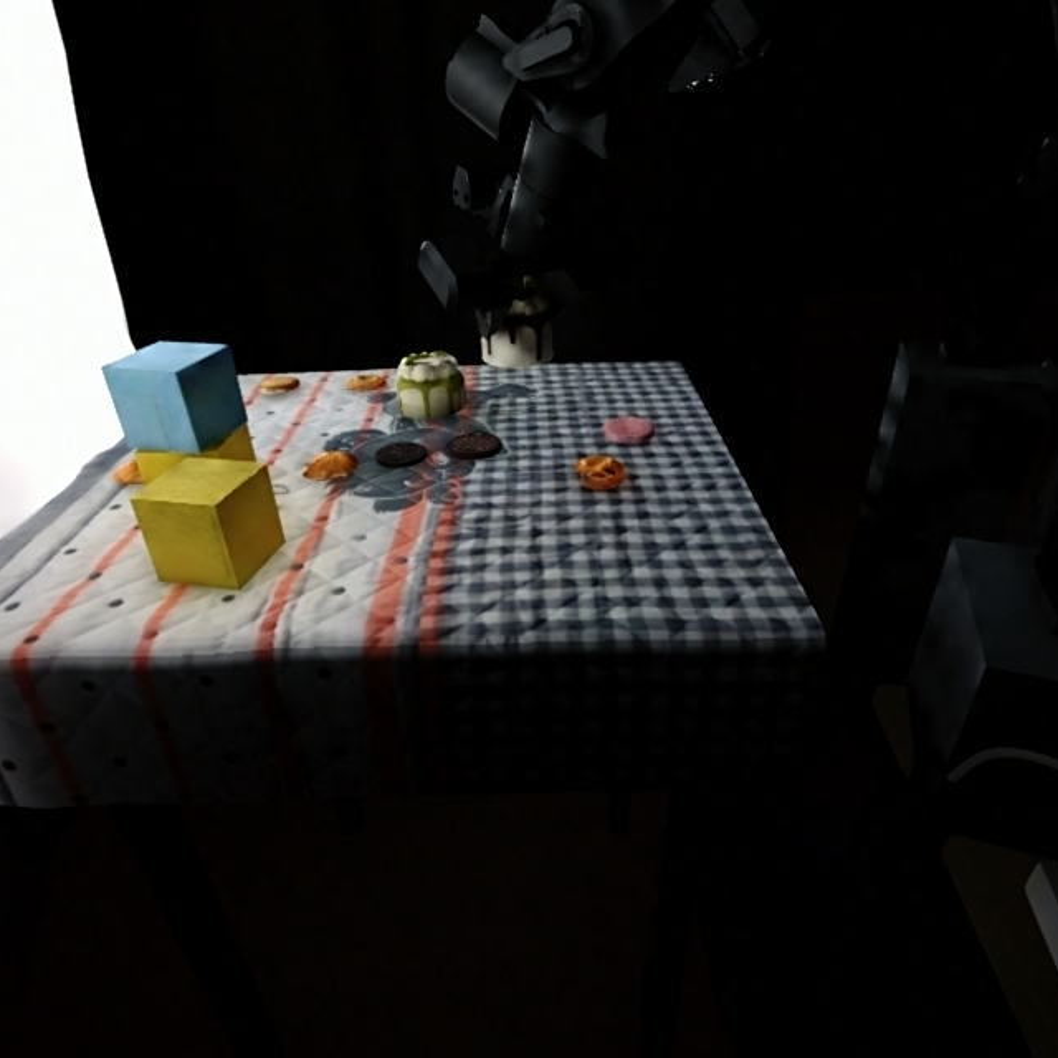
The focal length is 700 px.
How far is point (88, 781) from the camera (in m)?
0.448
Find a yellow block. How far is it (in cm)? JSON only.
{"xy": [223, 508], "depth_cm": 42.6}
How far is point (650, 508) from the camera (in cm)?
51.9
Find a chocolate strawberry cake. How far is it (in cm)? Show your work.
Pixel: (531, 341)
Endpoints: (517, 283), (517, 366)
Size in pixels = 366 - 283 = 83 px
Physical size ~ 7.1 cm
Distance = focal length * physical size / size in pixels = 700 * 7.1 / 83 = 59.9 cm
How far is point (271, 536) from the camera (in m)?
0.480
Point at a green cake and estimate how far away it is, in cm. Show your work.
Pixel: (433, 379)
Endpoints: (397, 390), (464, 380)
Size in pixels = sqrt((464 - 397)**2 + (390 - 380)**2) = 68 px
Physical size ~ 6.6 cm
Distance = focal length * physical size / size in pixels = 700 * 6.6 / 68 = 67.9 cm
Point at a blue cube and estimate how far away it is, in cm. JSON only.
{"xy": [195, 379], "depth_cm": 48.2}
